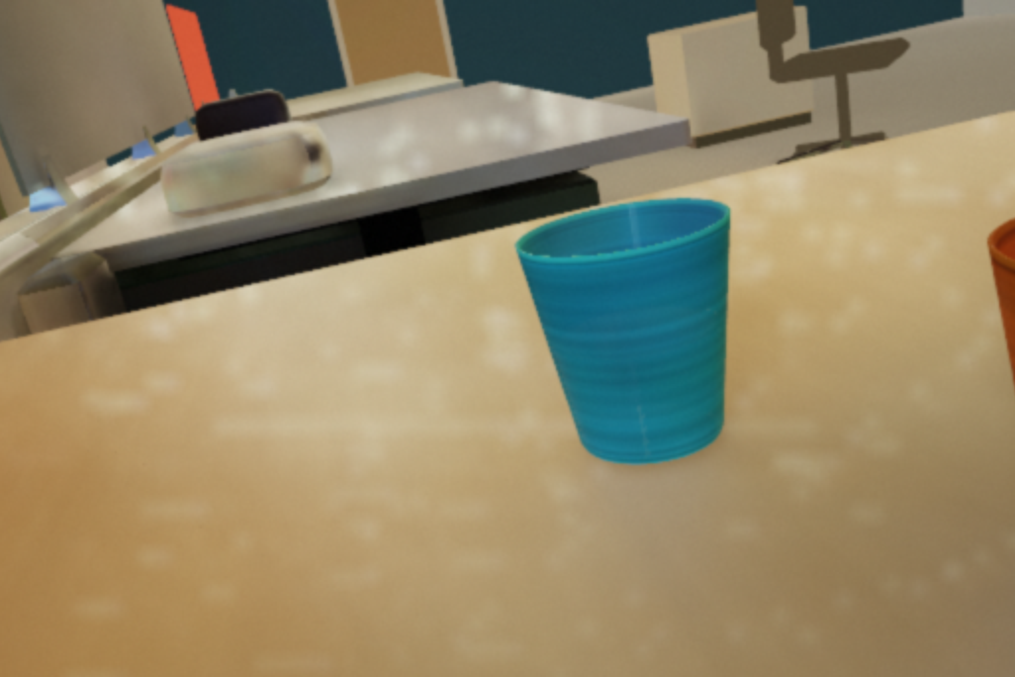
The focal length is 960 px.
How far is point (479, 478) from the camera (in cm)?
36.6
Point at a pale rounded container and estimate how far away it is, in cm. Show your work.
Location: (194, 189)
Endpoints: (162, 187), (330, 150)
Size in pixels = sqrt((330 - 162)^2 + (187 - 150)^2) = 172 px
True size ≈ 20.7 cm
Depth = focal length * true size / size in pixels = 960 * 20.7 / 172 = 115.5 cm
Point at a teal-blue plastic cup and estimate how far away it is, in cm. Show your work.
Location: (638, 262)
Endpoints: (550, 351), (727, 315)
Size in pixels = sqrt((727 - 550)^2 + (351 - 315)^2) = 181 px
True size ≈ 6.4 cm
Depth = focal length * true size / size in pixels = 960 * 6.4 / 181 = 33.9 cm
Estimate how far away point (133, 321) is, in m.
0.744
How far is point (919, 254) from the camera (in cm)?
51.3
